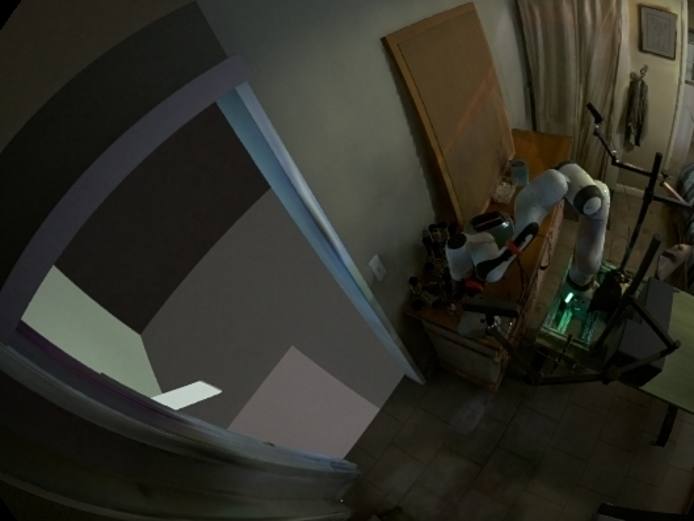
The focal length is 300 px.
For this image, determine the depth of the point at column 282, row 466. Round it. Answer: About 1.1 m.
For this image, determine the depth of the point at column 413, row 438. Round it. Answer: About 1.7 m.
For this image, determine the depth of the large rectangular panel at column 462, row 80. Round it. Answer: About 1.2 m.
